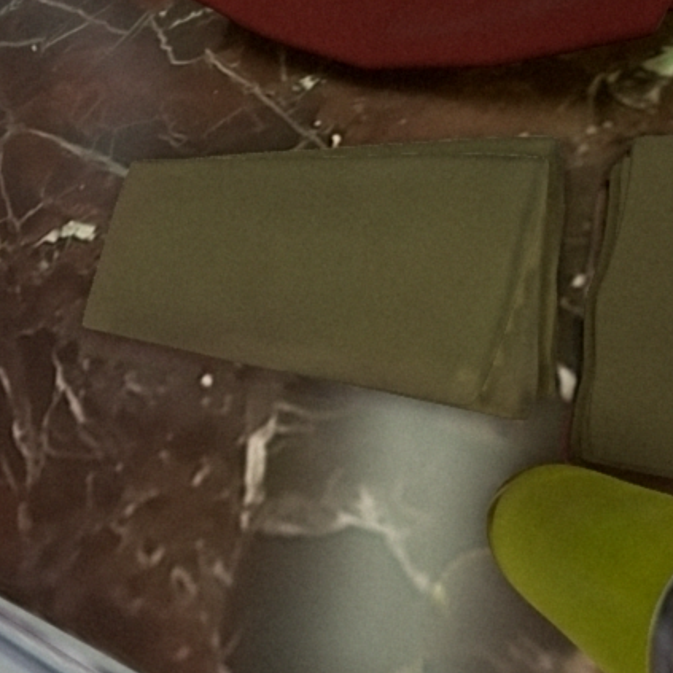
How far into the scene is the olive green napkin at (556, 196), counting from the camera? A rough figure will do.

roughly 22cm

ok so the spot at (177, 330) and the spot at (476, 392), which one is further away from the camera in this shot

the spot at (177, 330)

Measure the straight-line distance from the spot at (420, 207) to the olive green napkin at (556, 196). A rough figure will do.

roughly 6cm

